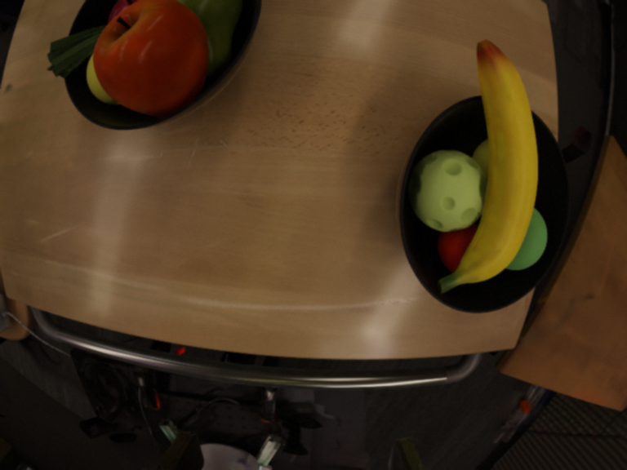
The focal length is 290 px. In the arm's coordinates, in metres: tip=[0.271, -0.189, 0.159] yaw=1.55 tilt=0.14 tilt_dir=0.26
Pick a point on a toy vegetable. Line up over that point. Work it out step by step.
Toy vegetable: at (79, 50)
Where the gripper would land: (298, 301)
Gap right in the picture ≈ -0.172 m
Gap up in the picture ≈ 0.226 m
Picture right, in the arm's axes = (cos(yaw), sin(yaw)) = (cos(1.55), sin(1.55)) = (0.021, 1.000)
Picture up, in the arm's axes = (-sin(yaw), cos(yaw)) = (-1.000, 0.021)
Move = gap right · picture right + gap up · picture up = -0.172 · (0.021, 1.000) + 0.226 · (-1.000, 0.021) = (-0.230, -0.167) m
Target = tip + move = (0.271, -0.189) + (-0.230, -0.167) = (0.041, -0.356) m
Length of the move = √((-0.230)² + (-0.167)²) = 0.284 m
Lined up already (within 0.02 m)? 0.284 ≥ 0.02, so no
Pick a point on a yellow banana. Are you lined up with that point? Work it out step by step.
Yellow banana: at (490, 259)
Where the gripper would land: (298, 301)
Gap right in the picture ≈ 0.135 m
Gap up in the picture ≈ 0.060 m
Picture right, in the arm's axes = (cos(yaw), sin(yaw)) = (cos(1.55), sin(1.55)) = (0.021, 1.000)
Picture up, in the arm's axes = (-sin(yaw), cos(yaw)) = (-1.000, 0.021)
Move = gap right · picture right + gap up · picture up = 0.135 · (0.021, 1.000) + 0.060 · (-1.000, 0.021) = (-0.057, 0.136) m
Target = tip + move = (0.271, -0.189) + (-0.057, 0.136) = (0.214, -0.053) m
Length of the move = √((-0.057)² + 0.136²) = 0.147 m
Lined up (within 0.02 m)? 0.147 ≥ 0.02, so no
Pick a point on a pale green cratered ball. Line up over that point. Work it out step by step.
Pale green cratered ball: at (447, 197)
Where the gripper would land: (298, 301)
Gap right in the picture ≈ 0.104 m
Gap up in the picture ≈ 0.100 m
Picture right, in the arm's axes = (cos(yaw), sin(yaw)) = (cos(1.55), sin(1.55)) = (0.021, 1.000)
Picture up, in the arm's axes = (-sin(yaw), cos(yaw)) = (-1.000, 0.021)
Move = gap right · picture right + gap up · picture up = 0.104 · (0.021, 1.000) + 0.100 · (-1.000, 0.021) = (-0.098, 0.106) m
Target = tip + move = (0.271, -0.189) + (-0.098, 0.106) = (0.173, -0.083) m
Length of the move = √((-0.098)² + 0.106²) = 0.144 m
Lined up already (within 0.02 m)? 0.144 ≥ 0.02, so no
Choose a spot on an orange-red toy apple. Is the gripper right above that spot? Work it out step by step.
Orange-red toy apple: at (154, 55)
Where the gripper would land: (298, 301)
Gap right in the picture ≈ -0.074 m
Gap up in the picture ≈ 0.184 m
Picture right, in the arm's axes = (cos(yaw), sin(yaw)) = (cos(1.55), sin(1.55)) = (0.021, 1.000)
Picture up, in the arm's axes = (-sin(yaw), cos(yaw)) = (-1.000, 0.021)
Move = gap right · picture right + gap up · picture up = -0.074 · (0.021, 1.000) + 0.184 · (-1.000, 0.021) = (-0.186, -0.070) m
Target = tip + move = (0.271, -0.189) + (-0.186, -0.070) = (0.085, -0.259) m
Length of the move = √((-0.186)² + (-0.070)²) = 0.199 m
Lined up (within 0.02 m)? 0.199 ≥ 0.02, so no
